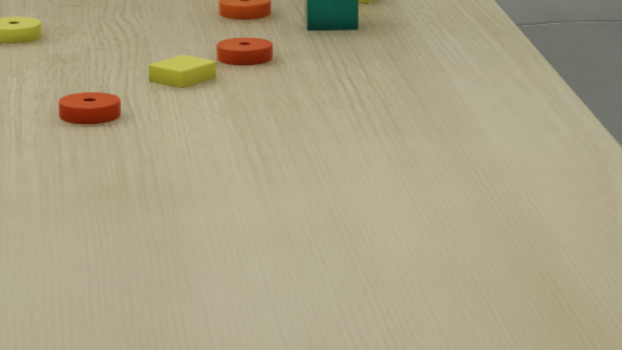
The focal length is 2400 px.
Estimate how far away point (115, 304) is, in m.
1.095
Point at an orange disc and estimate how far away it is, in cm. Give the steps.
Position in the image: (243, 49)
Edge pixels: (216, 51), (272, 51)
Span in pixels = 272 - 216 = 56 px
Physical span ≈ 3.6 cm
Depth = focal length · physical span / span in pixels = 2400 · 3.6 / 56 = 154.3 cm
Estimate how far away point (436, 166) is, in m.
1.308
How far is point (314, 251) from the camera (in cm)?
116.8
